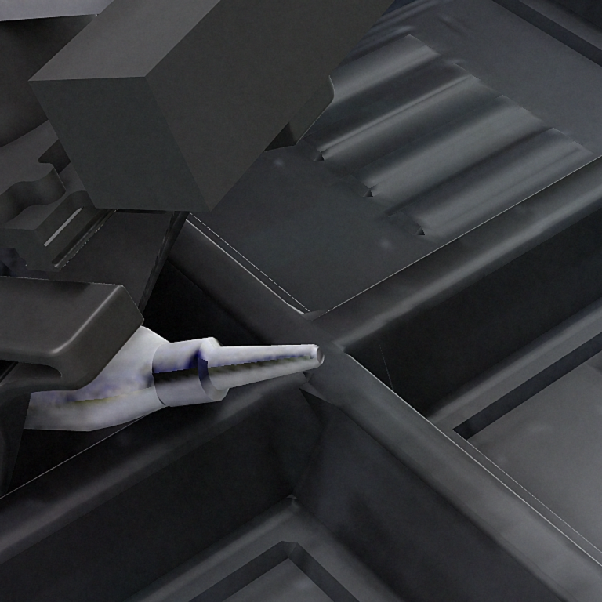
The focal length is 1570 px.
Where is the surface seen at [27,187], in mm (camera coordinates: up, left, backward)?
(21, 51, -293)

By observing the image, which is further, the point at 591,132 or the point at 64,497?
the point at 591,132

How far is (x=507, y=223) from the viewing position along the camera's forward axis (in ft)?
1.469

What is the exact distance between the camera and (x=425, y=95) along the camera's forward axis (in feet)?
1.777

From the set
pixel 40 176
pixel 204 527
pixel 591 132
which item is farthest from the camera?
pixel 591 132

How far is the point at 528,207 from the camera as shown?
0.454m

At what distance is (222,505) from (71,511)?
4.4cm

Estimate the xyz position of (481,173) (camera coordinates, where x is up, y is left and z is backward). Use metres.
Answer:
(0.042, -0.059, -0.513)

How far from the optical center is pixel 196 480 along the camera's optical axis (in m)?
0.387

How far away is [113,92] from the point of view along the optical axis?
236 mm

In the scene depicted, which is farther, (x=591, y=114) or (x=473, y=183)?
(x=591, y=114)

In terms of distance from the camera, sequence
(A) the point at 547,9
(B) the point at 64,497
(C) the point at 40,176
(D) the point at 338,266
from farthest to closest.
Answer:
(A) the point at 547,9 → (D) the point at 338,266 → (B) the point at 64,497 → (C) the point at 40,176

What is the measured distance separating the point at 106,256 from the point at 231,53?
160 millimetres

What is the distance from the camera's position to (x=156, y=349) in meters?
0.387

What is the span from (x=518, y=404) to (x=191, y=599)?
0.375ft

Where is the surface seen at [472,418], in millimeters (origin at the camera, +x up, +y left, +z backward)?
(-32, -47, -433)

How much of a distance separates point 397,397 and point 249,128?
16.1 centimetres

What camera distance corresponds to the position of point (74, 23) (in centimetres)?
31.4

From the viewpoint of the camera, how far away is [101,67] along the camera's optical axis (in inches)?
9.39

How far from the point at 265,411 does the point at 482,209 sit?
139mm

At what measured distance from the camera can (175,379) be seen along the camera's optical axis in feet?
1.246

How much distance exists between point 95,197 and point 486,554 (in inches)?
6.20

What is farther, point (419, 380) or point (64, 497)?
point (419, 380)
